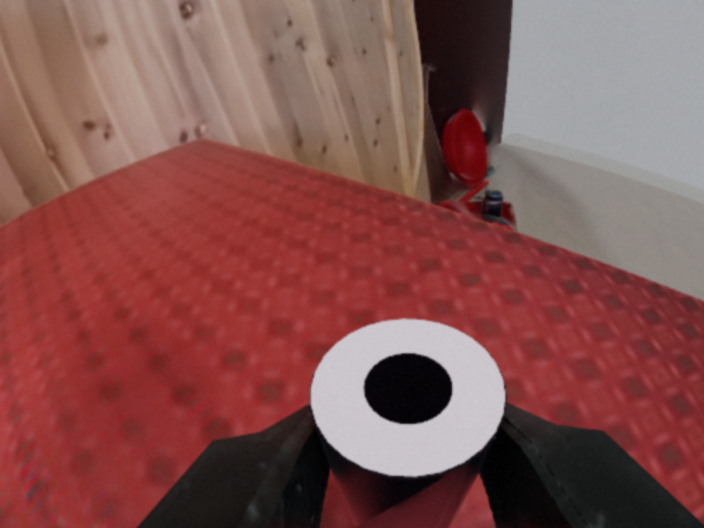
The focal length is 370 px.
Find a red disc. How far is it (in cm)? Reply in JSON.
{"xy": [442, 135], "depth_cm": 189.0}
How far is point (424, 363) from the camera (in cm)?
5.7
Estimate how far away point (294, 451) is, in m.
0.039
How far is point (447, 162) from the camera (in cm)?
190.7
